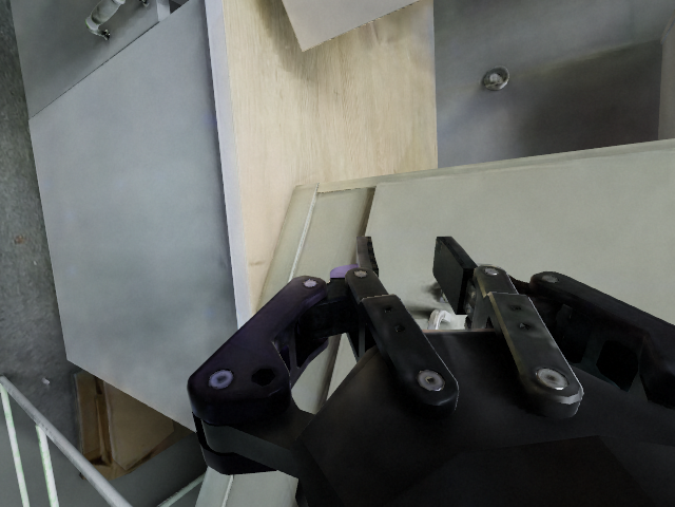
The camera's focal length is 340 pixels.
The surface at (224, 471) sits 84 millimeters from the camera.
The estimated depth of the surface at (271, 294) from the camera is 388 millimeters.
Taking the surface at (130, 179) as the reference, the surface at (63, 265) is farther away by 243 millimeters.
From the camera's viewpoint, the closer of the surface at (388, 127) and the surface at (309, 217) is the surface at (309, 217).
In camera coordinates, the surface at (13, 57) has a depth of 867 millimeters.
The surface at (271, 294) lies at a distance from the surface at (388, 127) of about 429 millimeters.
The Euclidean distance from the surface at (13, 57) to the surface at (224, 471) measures 1251 millimeters.
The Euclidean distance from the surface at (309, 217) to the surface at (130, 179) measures 351 millimeters.
